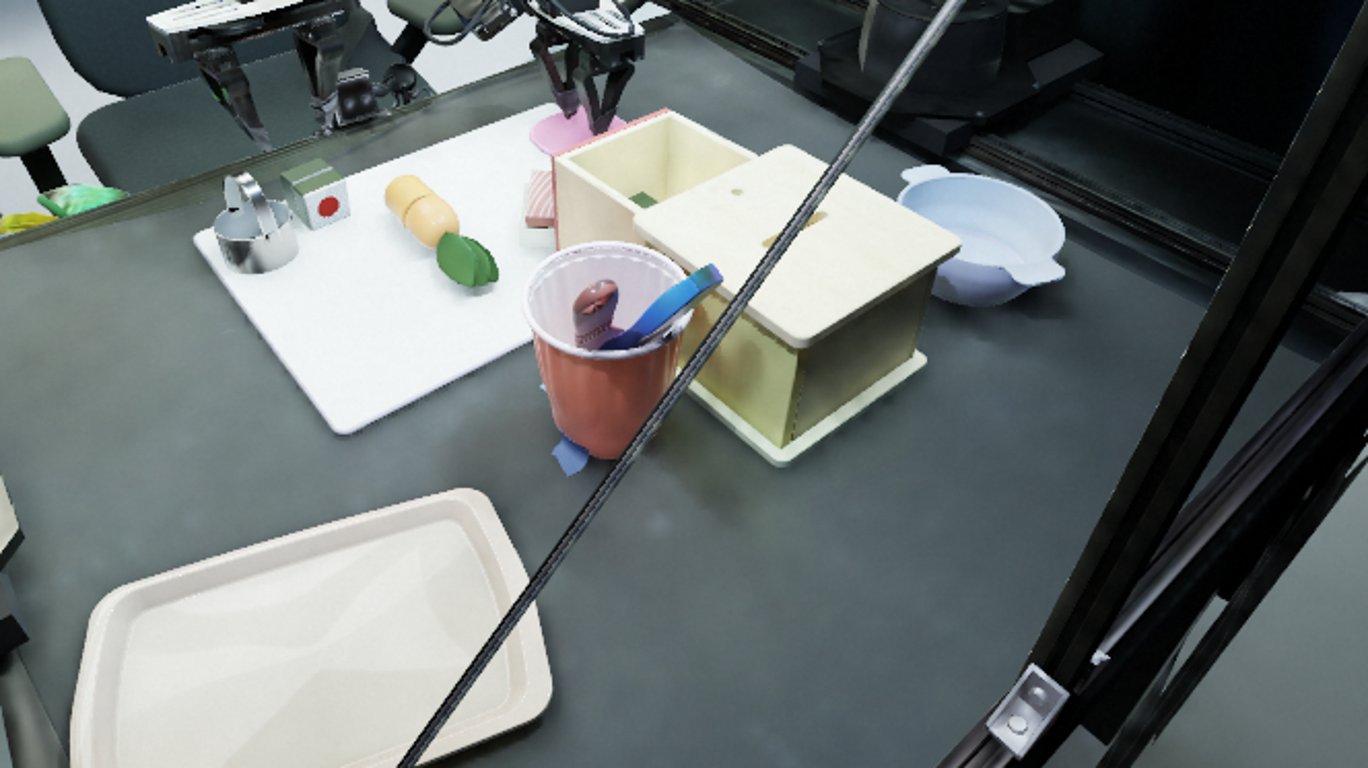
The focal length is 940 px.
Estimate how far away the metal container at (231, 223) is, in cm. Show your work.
Actual size: about 7.9 cm
Edges: (236, 173), (269, 271)
Size in pixels = sqrt((269 - 236)^2 + (271 - 173)^2) = 103 px
Depth = focal length * actual size / size in pixels = 940 * 7.9 / 103 = 72.1 cm
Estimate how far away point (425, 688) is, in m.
0.48
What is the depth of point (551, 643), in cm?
49.9
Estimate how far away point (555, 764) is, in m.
0.45
